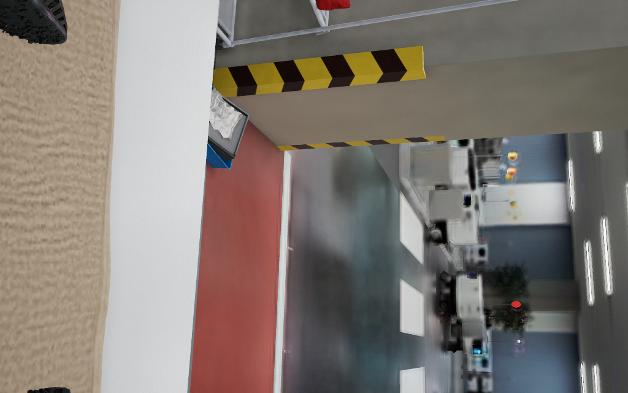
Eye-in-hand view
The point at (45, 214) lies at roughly fourteen inches from the camera.
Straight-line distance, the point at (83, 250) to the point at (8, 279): two inches.
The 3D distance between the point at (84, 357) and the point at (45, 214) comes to four inches.
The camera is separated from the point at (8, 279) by thirteen inches.
